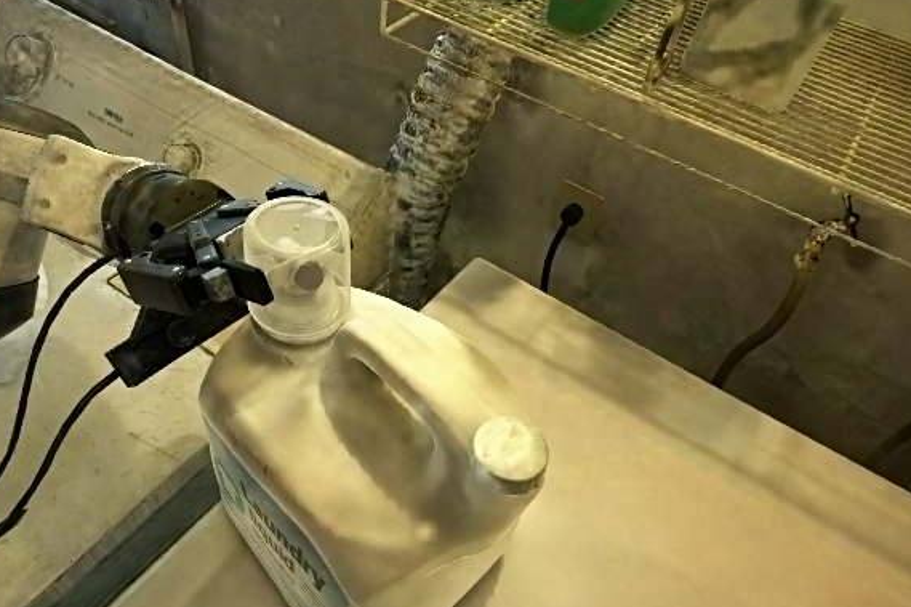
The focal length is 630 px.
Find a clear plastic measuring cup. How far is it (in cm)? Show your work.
Position in the image: (276, 241)
Edge pixels: (296, 197), (296, 335)
Apparent span = 335 - 197 = 138 px
Physical span ~ 8.2 cm
Distance = focal length * physical span / apparent span = 630 * 8.2 / 138 = 37.4 cm
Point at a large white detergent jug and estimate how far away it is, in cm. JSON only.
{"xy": [391, 497], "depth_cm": 33.6}
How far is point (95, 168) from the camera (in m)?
0.442
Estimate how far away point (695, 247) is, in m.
0.879
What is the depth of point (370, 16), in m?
0.961
